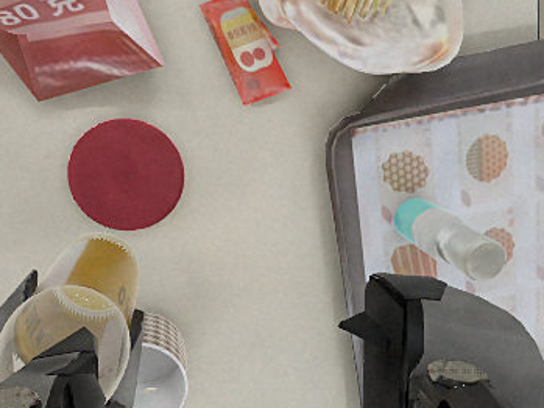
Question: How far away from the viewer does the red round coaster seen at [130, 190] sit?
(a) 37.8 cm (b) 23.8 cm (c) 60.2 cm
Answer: (a) 37.8 cm

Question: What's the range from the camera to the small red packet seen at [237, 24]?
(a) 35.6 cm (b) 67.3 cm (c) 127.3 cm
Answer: (a) 35.6 cm

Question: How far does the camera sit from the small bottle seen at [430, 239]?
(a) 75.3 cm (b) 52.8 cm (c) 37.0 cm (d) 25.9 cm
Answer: (c) 37.0 cm

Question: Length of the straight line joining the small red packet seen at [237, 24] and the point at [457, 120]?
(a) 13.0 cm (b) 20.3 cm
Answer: (b) 20.3 cm

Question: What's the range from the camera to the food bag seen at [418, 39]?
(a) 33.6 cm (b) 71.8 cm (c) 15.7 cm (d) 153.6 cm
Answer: (a) 33.6 cm

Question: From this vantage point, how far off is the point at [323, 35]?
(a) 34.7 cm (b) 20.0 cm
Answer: (a) 34.7 cm

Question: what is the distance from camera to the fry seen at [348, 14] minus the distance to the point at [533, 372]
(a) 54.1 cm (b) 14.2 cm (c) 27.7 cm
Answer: (c) 27.7 cm

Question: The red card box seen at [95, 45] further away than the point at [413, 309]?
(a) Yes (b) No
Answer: (a) Yes

